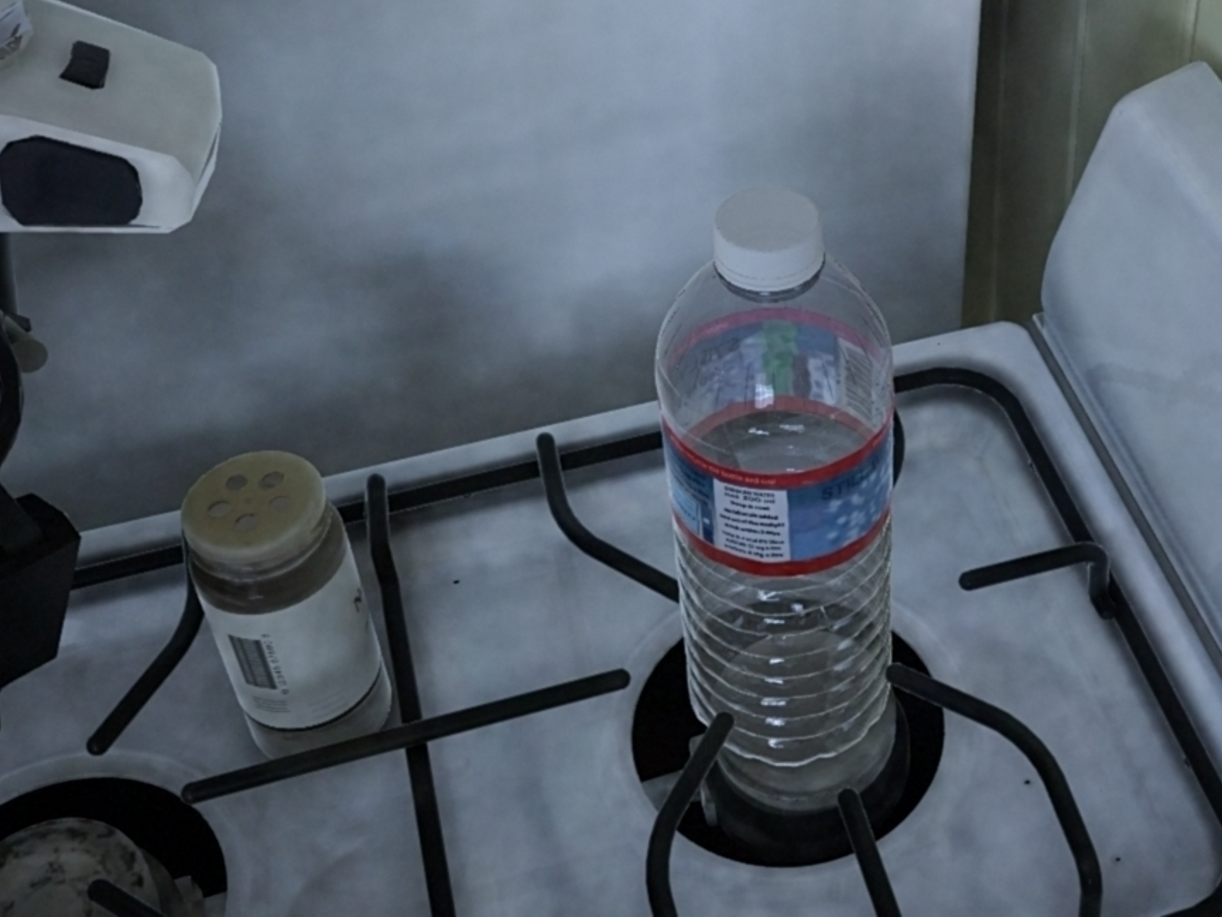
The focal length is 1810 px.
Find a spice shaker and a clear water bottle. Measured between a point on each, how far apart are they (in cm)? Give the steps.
Spice shaker: pixel (295, 598), depth ≈ 53.0 cm
Clear water bottle: pixel (755, 637), depth ≈ 51.5 cm
Difference across the image ≈ 13.5 cm
Depth difference = 53.0 - 51.5 = 1.5 cm
Straight-line distance = √(difference across the image² + depth difference²) = √(13.5² + 1.5²) = 13.6 cm
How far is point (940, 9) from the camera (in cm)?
66.2
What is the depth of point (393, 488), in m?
0.637
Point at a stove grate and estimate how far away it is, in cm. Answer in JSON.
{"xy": [437, 728], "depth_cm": 53.2}
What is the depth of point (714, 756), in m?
0.526
